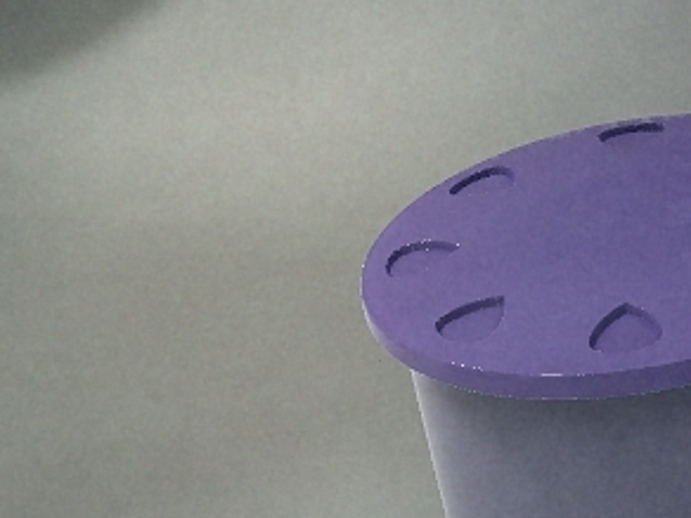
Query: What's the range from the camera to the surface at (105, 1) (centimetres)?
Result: 90.4 cm
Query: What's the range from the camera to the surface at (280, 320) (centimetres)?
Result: 77.2 cm
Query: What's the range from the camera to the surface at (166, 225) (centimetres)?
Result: 81.2 cm
